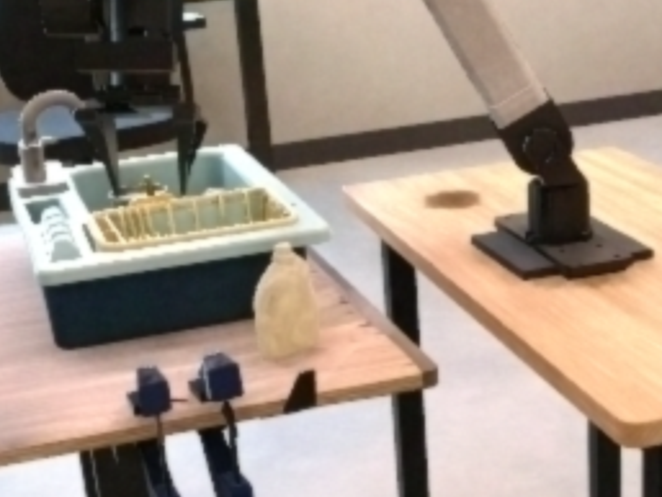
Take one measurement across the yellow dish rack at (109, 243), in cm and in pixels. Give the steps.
Real size ≈ 18.4 cm
Edge pixels: (92, 234), (288, 203)
Size in the image = sqrt((288 - 92)^2 + (234 - 203)^2) = 198 px
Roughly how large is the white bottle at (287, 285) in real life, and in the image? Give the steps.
Real size ≈ 9.6 cm
Edge pixels: (287, 242), (287, 355)
Size in the image = 355 - 242 = 113 px
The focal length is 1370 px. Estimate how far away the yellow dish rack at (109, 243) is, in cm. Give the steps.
Depth = focal length * real size / size in the image = 1370 * 18.4 / 198 = 127.3 cm
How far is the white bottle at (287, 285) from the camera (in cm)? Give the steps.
Depth = focal length * real size / size in the image = 1370 * 9.6 / 113 = 116.4 cm
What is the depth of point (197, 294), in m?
1.228
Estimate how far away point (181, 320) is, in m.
1.233
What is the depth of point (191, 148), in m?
1.364
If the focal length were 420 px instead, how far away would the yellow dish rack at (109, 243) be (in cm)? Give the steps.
Depth = focal length * real size / size in the image = 420 * 18.4 / 198 = 39.0 cm
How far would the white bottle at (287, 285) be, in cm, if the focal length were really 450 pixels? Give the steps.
Depth = focal length * real size / size in the image = 450 * 9.6 / 113 = 38.2 cm
